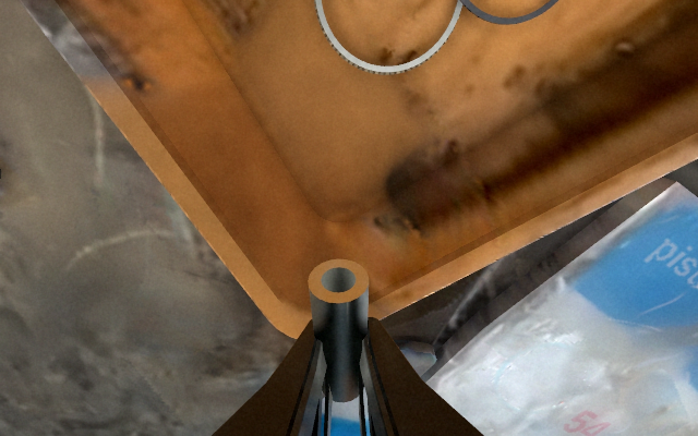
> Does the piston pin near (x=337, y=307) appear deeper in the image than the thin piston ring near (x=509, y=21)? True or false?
false
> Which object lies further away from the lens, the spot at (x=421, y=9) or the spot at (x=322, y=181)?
the spot at (x=322, y=181)
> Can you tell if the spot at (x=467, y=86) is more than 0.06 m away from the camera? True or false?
true
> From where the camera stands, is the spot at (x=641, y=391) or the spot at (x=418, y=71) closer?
the spot at (x=418, y=71)
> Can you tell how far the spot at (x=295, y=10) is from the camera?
roughly 0.126 m
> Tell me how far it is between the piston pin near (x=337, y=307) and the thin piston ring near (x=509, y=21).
roughly 0.123 m
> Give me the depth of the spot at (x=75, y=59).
roughly 0.094 m
